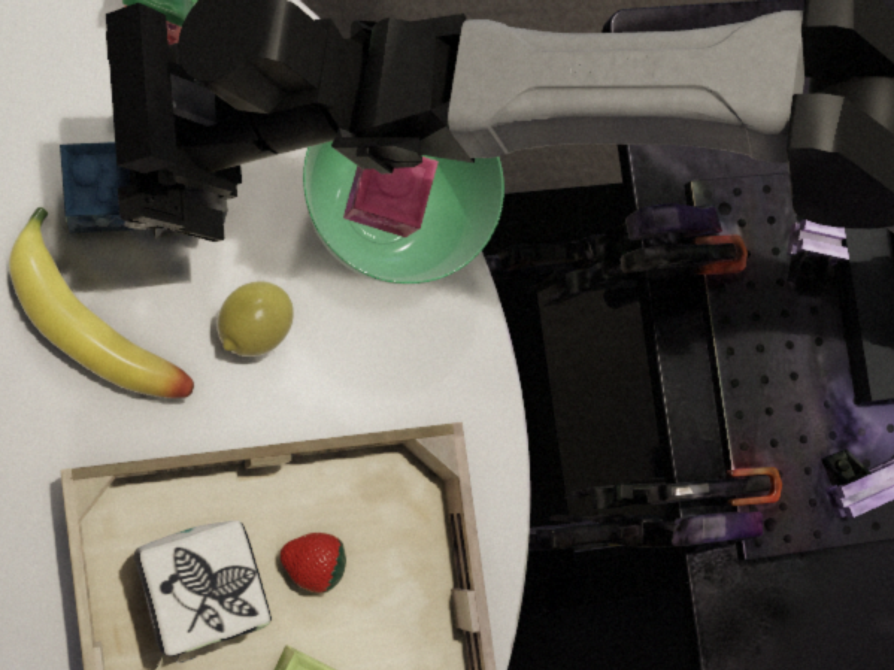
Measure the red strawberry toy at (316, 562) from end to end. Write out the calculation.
Actual span ≈ 4.9 cm
Endpoints: (280, 562), (346, 562)
Apparent span = 346 − 280 = 66 px
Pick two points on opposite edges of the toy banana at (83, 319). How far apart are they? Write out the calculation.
Actual span ≈ 15.2 cm
Endpoints: (15, 240), (150, 395)
Apparent span = √((150 − 15)² + (395 − 240)²) = 206 px
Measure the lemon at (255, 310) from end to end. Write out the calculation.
Actual span ≈ 5.7 cm
Endpoints: (255, 280), (255, 356)
Apparent span = 356 − 280 = 76 px
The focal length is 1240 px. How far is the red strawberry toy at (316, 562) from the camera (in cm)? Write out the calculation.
Depth = focal length × actual span / apparent span = 1240 × 4.9 / 66 = 92.1 cm
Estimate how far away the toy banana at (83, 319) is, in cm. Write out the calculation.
Depth = focal length × actual span / apparent span = 1240 × 15.2 / 206 = 91.5 cm
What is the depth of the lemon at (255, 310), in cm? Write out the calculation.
Depth = focal length × actual span / apparent span = 1240 × 5.7 / 76 = 93.0 cm
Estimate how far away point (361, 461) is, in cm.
96.6
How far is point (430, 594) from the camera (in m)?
0.966
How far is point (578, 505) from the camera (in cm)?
176.7
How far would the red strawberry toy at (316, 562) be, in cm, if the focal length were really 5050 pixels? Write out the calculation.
Depth = focal length × actual span / apparent span = 5050 × 4.9 / 66 = 374.9 cm
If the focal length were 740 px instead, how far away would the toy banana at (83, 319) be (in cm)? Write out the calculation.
Depth = focal length × actual span / apparent span = 740 × 15.2 / 206 = 54.6 cm
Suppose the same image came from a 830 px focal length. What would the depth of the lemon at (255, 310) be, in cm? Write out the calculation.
Depth = focal length × actual span / apparent span = 830 × 5.7 / 76 = 62.2 cm
